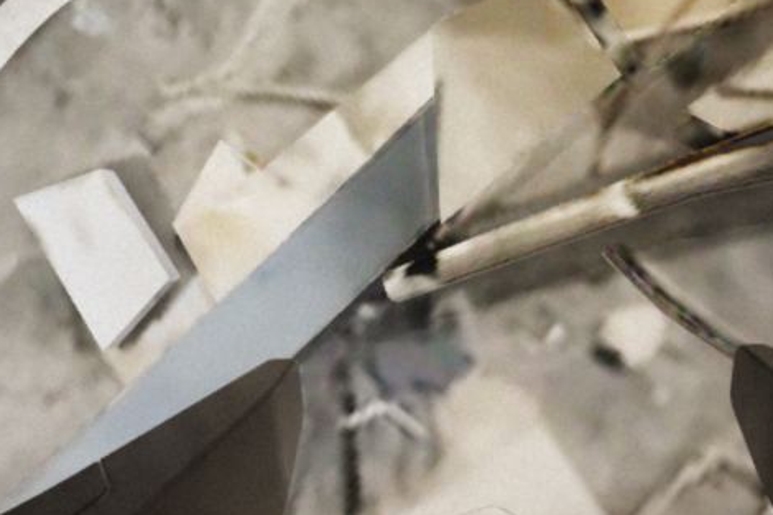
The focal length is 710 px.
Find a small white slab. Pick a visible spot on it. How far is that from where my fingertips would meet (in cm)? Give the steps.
Where the fingertips would meet: pixel (518, 383), depth: about 11.1 cm
Small white slab: pixel (129, 262), depth: about 17.0 cm
Ahead = object depth - fingertip depth = 17.0 - 11.1 = 5.9 cm
Right of the fingertips: about -9.1 cm
Down from the fingertips: about -1.6 cm
Straight-line distance = sqrt(ahead^2 + right^2 + down^2) = sqrt(5.9^2 + (-9.1)^2 + (-1.6)^2) = 11.0 cm
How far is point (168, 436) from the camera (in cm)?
7.9
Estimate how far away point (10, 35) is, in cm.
18.2
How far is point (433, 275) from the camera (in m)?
0.16
